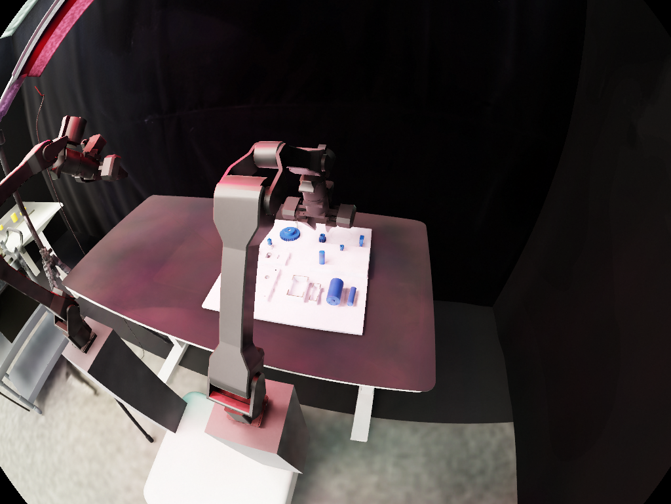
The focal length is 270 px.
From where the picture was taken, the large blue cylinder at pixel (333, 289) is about 612 mm away.
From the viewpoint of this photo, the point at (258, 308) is 604 mm away.
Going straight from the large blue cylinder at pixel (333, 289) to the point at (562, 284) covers 982 mm.
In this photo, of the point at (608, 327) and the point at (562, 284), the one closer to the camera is the point at (608, 327).
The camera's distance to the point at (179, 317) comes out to 576 mm.
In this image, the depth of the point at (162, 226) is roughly 867 mm.
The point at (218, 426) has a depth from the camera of 395 mm.
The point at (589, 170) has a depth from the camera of 692 mm.
